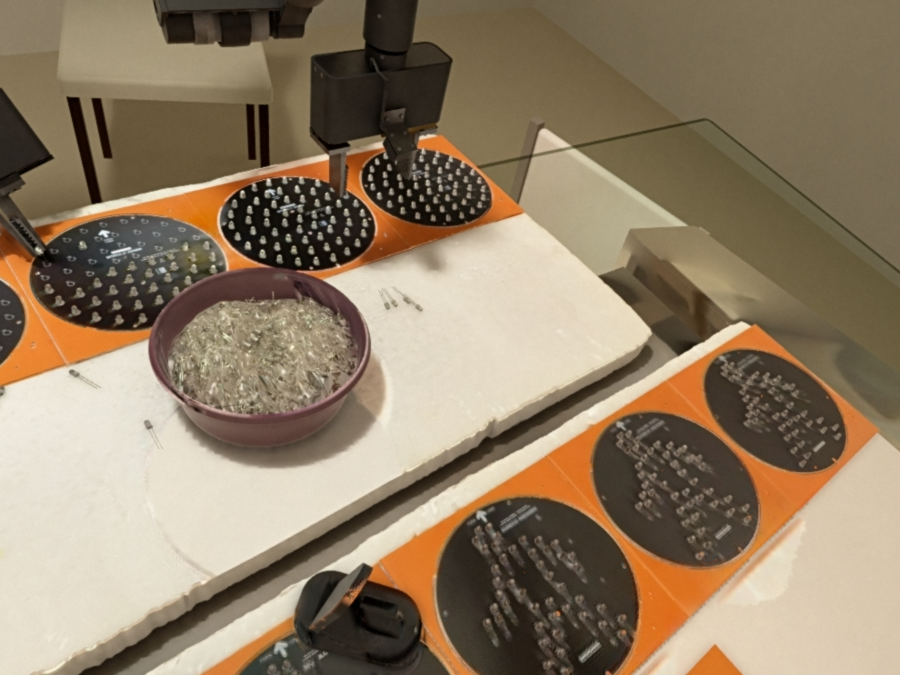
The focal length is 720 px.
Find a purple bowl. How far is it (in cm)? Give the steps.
Position in the image: (164, 324)
Opposite edges: (188, 415), (334, 287)
Span in pixels = sqrt((334 - 188)^2 + (415 - 287)^2) = 194 px
Actual span: about 19.0 cm
Depth = focal length * actual span / span in pixels = 720 * 19.0 / 194 = 70.5 cm
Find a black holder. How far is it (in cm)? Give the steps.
Position in the image: (321, 610)
Opposite edges: (300, 595), (421, 627)
Span in pixels = sqrt((421 - 300)^2 + (627 - 595)^2) = 125 px
Actual span: about 10.2 cm
Depth = focal length * actual span / span in pixels = 720 * 10.2 / 125 = 58.8 cm
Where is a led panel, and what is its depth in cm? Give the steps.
Position in the image: (627, 474)
Opposite edges: (608, 417), (744, 562)
Span in pixels = sqrt((744 - 608)^2 + (562 - 417)^2) = 199 px
Actual span: about 20.6 cm
Depth = focal length * actual span / span in pixels = 720 * 20.6 / 199 = 74.5 cm
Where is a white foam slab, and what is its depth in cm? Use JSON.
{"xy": [874, 596], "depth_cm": 74.2}
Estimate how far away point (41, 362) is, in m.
0.696
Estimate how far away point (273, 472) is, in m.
0.683
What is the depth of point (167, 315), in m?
0.684
